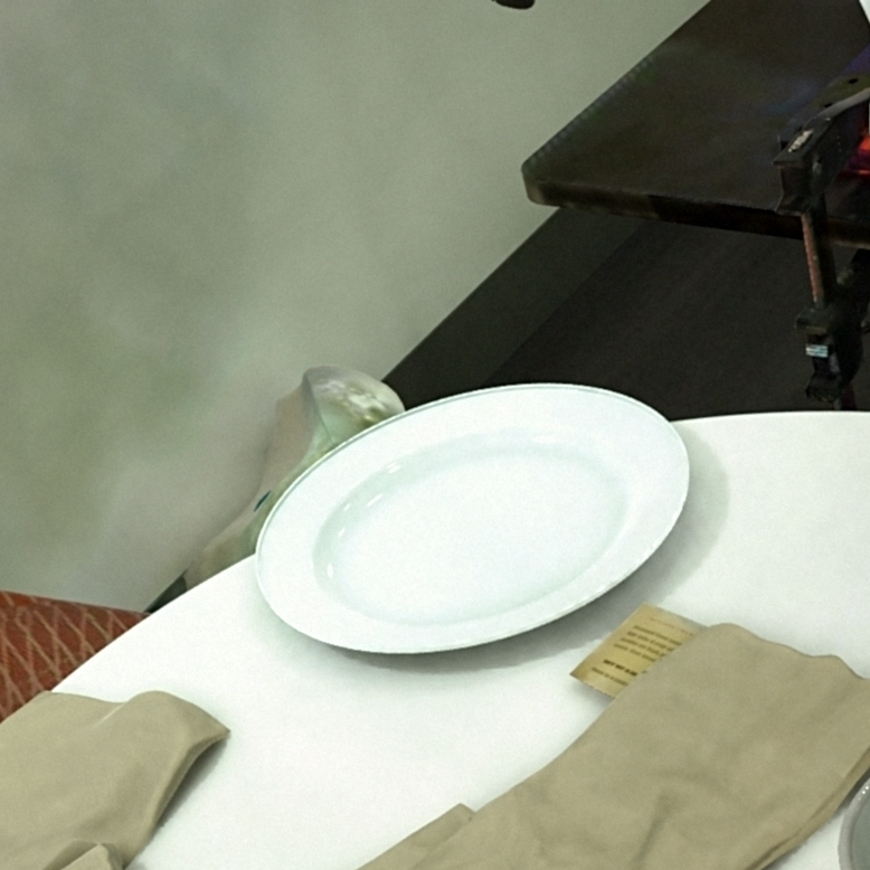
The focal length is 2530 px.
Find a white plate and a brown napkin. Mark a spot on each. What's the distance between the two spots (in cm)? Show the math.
White plate: at (482, 475), depth ~ 112.6 cm
Brown napkin: at (735, 741), depth ~ 93.0 cm
Gap across the image ~ 13.6 cm
Depth gap = 112.6 - 93.0 = 19.6 cm
Total distance = sqrt(gap across the image**2 + depth gap**2) = sqrt(13.6**2 + 19.6**2) = 23.9 cm
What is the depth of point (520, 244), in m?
2.656
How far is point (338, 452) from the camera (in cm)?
115.0
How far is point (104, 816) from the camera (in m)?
0.987
